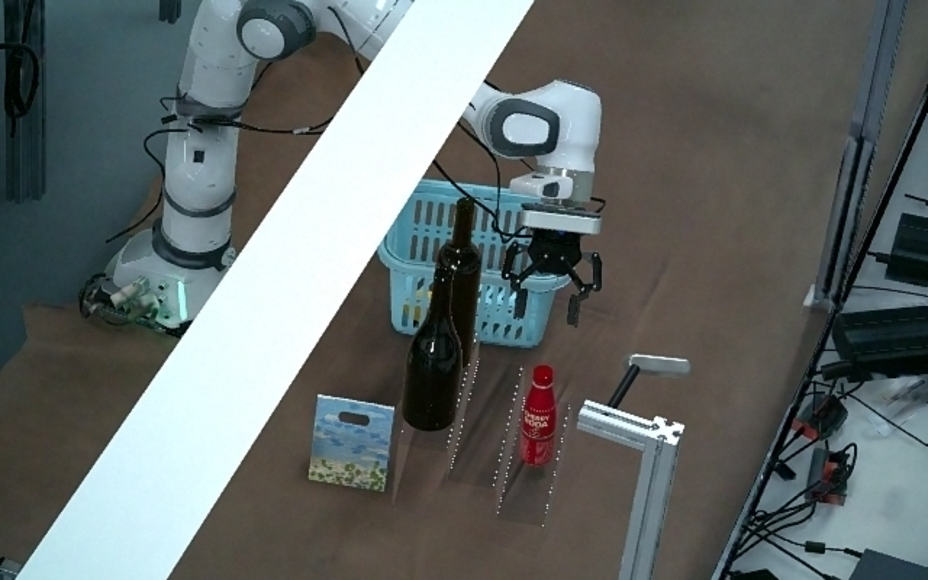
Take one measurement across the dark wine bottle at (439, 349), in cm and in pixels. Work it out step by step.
Real span ≈ 8.1 cm
Edges: (409, 346), (462, 352)
Apparent span = √((462 − 409)² + (352 − 346)²) = 53 px
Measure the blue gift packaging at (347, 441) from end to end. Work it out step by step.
Real span ≈ 12.1 cm
Edges: (313, 436), (389, 449)
Apparent span = √((389 − 313)² + (449 − 436)²) = 77 px
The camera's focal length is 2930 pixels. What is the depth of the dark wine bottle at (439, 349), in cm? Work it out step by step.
Distance = focal length × real span / apparent span = 2930 × 8.1 / 53 = 447.8 cm
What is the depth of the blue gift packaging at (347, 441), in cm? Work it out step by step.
Distance = focal length × real span / apparent span = 2930 × 12.1 / 77 = 460.4 cm
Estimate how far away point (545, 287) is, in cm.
477.6
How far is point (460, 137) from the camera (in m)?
5.312
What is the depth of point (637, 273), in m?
5.081
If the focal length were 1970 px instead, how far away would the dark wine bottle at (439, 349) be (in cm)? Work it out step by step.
Distance = focal length × real span / apparent span = 1970 × 8.1 / 53 = 301.1 cm
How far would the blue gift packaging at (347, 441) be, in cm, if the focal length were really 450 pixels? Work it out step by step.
Distance = focal length × real span / apparent span = 450 × 12.1 / 77 = 70.7 cm
